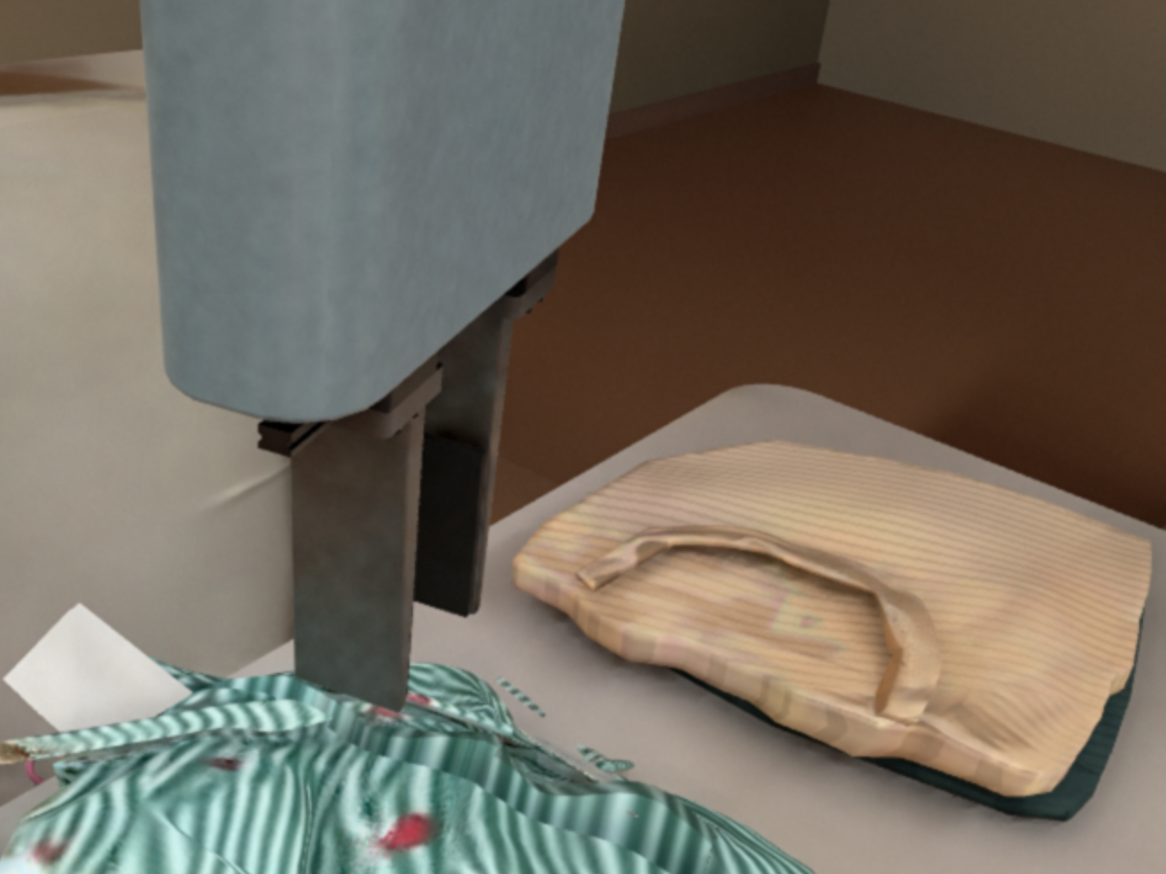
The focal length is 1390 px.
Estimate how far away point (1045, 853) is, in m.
0.516
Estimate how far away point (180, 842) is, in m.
0.367
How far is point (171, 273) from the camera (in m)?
0.247
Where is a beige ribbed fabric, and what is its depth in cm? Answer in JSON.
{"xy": [921, 607], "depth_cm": 56.7}
